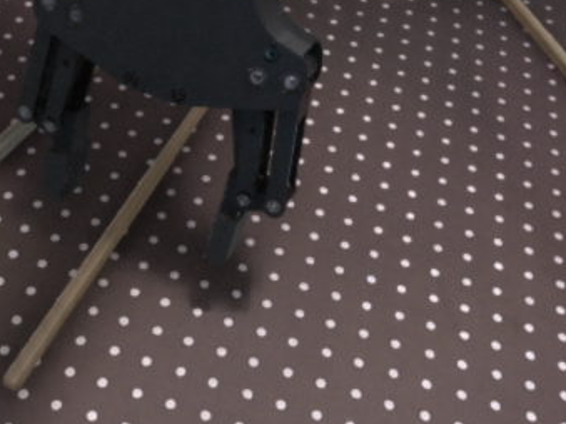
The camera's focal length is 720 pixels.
[request] How far apart, point to point, are pixel x=211, y=247 and the tan wooden chopstick near x=147, y=181? Measure in cm. Just the number.
[reply] 5.6
[request] Report the depth value at pixel x=167, y=99. Measure in cm. Just the number.
[reply] 22.2
[request] What's the camera depth reading for the tan wooden chopstick near x=147, y=181? Measure in cm. Just the number.
[reply] 28.5
[request] Distance, the greyish wooden chopstick near x=14, y=131 to pixel x=251, y=161? Measure in cm. Just the number.
[reply] 11.8
[request] Pixel x=251, y=161 — depth? Measure in cm. Just the number.
[reply] 22.8
[request] checking depth order, pixel x=226, y=251 or the greyish wooden chopstick near x=14, y=131 nearer the camera?
[reply] pixel x=226, y=251
[request] Compute the norm of the vector from pixel x=167, y=99 to pixel x=226, y=251. Measure in cm. Just the number.
[reply] 5.6
